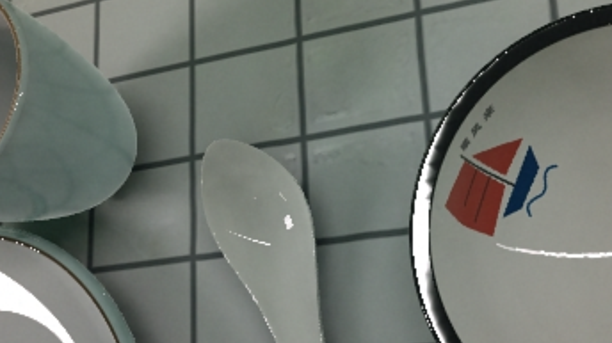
Question: Tell me the distance from the viewpoint to the white spoon at (244, 223). Use mm.
Answer: From where the picture was taken, the white spoon at (244, 223) is about 243 mm away.

Question: Roughly how far is the point at (64, 299) from the white spoon at (244, 223) in the actual scene? Use mm.
Answer: The white spoon at (244, 223) lies at a distance from the point at (64, 299) of about 77 mm.

Question: What is the depth value of the point at (324, 191)? Use mm.
Answer: The point at (324, 191) sits 242 mm from the camera.

